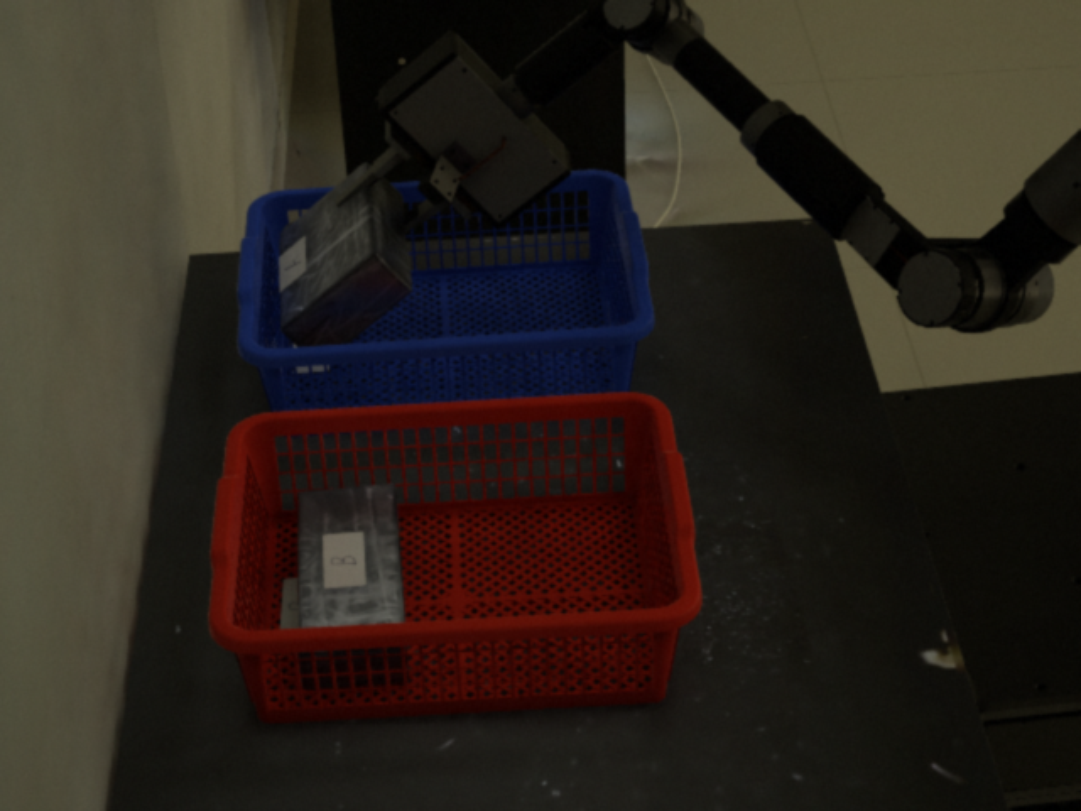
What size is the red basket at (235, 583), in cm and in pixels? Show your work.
True size ≈ 34.0 cm
Edges: (213, 571), (694, 544)
Apparent size = sqrt((694 - 213)^2 + (571 - 544)^2) = 482 px
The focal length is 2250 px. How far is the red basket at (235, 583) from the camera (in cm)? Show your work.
Distance from the camera = focal length * true size / apparent size = 2250 * 34.0 / 482 = 158.7 cm
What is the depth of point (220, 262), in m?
2.123
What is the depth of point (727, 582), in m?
1.702
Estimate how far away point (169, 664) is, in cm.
166.3
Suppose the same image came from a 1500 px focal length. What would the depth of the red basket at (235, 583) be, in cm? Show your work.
Distance from the camera = focal length * true size / apparent size = 1500 * 34.0 / 482 = 105.8 cm
